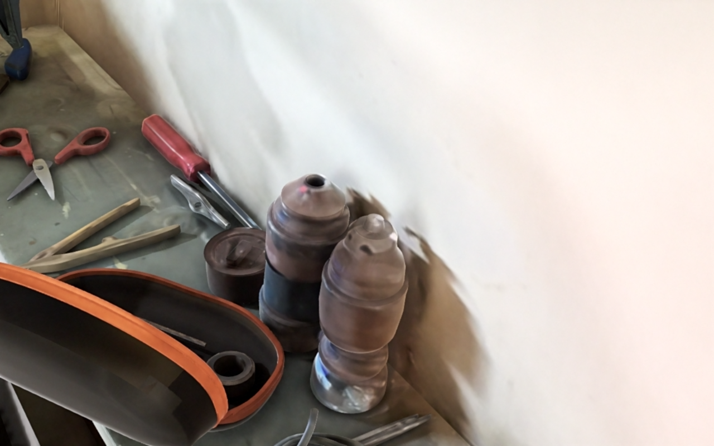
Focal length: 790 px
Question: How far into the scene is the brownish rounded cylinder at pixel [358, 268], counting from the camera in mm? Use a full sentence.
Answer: In this image, the depth of the brownish rounded cylinder at pixel [358, 268] is roughly 439 millimetres.

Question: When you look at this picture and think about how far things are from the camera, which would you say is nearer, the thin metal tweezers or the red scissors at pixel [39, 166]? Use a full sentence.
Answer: Comparing how far the thin metal tweezers and the red scissors at pixel [39, 166] are from the camera, the nearer is the thin metal tweezers.

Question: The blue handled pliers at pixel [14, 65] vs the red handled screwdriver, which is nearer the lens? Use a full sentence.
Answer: Of the red handled screwdriver and the blue handled pliers at pixel [14, 65], the one nearer the lens is the red handled screwdriver.

